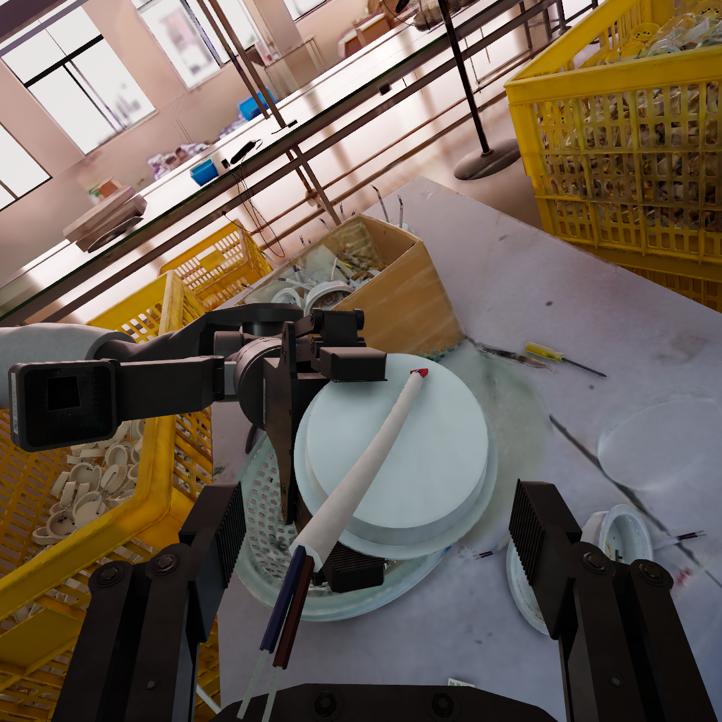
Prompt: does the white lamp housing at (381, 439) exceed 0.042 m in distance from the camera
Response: yes

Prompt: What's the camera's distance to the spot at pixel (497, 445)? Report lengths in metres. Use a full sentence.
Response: The picture puts the spot at pixel (497, 445) at a depth of 0.464 m.

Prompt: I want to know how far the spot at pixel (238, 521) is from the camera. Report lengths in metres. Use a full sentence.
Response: The distance between the camera and the spot at pixel (238, 521) comes out to 0.115 m.

